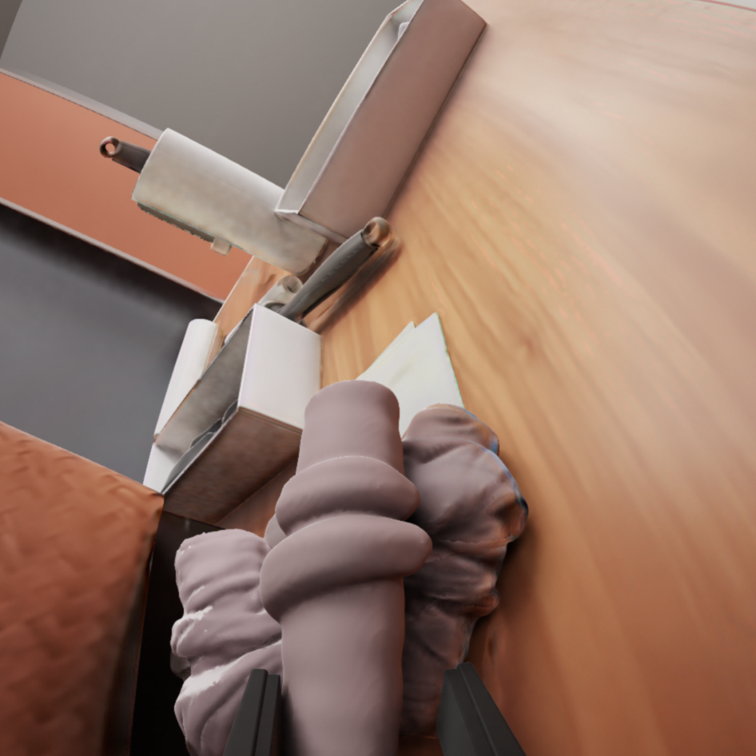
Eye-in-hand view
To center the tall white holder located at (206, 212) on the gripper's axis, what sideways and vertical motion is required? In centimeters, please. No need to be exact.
11 centimeters to the left and 20 centimeters up.
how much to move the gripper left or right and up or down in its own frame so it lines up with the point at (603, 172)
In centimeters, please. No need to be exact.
11 centimeters to the right and 16 centimeters up.
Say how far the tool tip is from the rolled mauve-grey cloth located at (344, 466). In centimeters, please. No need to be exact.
6 centimeters.
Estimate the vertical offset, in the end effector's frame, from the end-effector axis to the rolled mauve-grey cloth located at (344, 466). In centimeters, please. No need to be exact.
6 centimeters up.
